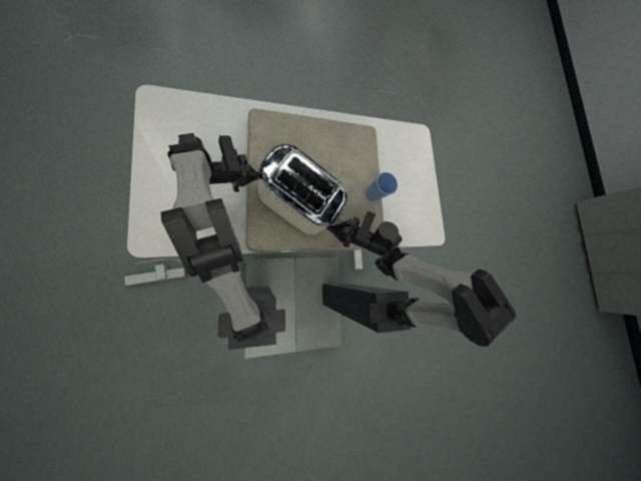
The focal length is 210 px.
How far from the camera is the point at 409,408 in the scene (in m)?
1.589

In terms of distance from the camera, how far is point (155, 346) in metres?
1.238

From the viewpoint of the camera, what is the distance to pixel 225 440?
49.66 inches

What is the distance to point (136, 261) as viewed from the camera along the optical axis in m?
1.273

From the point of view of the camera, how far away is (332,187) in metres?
0.622

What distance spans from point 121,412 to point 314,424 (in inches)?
43.30

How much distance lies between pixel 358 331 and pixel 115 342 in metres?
1.467

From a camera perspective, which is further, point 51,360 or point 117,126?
point 117,126

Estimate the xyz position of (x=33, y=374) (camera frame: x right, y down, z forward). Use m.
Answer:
(-1.454, 0.678, 1.087)

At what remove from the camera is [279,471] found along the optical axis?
1.311m

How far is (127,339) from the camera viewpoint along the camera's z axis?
120.8cm

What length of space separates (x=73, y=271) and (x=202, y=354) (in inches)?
33.20

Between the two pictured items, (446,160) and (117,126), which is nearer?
(117,126)

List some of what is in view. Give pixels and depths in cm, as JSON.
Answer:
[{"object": "blue cup", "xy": [383, 187], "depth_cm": 81.4}]

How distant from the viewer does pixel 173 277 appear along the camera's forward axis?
128.3 cm

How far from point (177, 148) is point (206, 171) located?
79 mm

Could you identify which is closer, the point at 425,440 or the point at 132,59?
the point at 132,59

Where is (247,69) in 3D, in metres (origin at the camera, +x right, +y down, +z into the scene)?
(-0.555, -1.305, 1.639)
